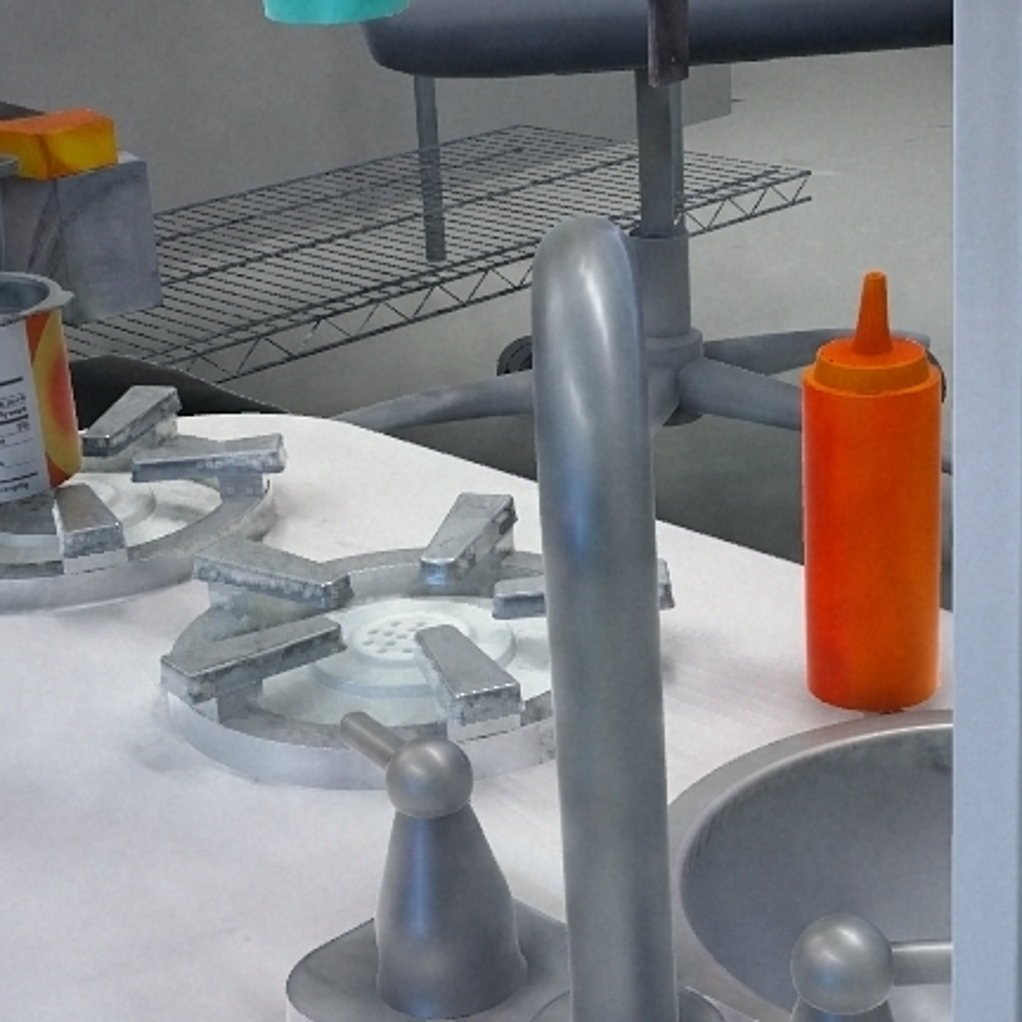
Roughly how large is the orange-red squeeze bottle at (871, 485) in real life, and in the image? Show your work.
Physical size ≈ 9.4 cm
Edge pixels: (871, 354), (871, 712)
Apparent size = 712 - 354 = 358 px
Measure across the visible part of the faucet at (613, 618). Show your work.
Physical size ≈ 1.9 cm
Edge pixels: (546, 623), (659, 616)
Apparent size = √((659 - 546)² + (623 - 616)²) = 113 px
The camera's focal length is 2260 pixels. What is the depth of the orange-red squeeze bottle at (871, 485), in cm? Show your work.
Depth = focal length · physical size / apparent size = 2260 · 9.4 / 358 = 59.3 cm
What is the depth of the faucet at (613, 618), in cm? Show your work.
Depth = focal length · physical size / apparent size = 2260 · 1.9 / 113 = 38.0 cm
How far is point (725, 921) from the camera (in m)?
0.53
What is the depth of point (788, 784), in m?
0.55
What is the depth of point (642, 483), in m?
0.37
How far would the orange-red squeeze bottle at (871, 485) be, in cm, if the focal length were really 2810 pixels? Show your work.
Depth = focal length · physical size / apparent size = 2810 · 9.4 / 358 = 73.8 cm
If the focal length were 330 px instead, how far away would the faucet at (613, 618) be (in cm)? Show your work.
Depth = focal length · physical size / apparent size = 330 · 1.9 / 113 = 5.5 cm
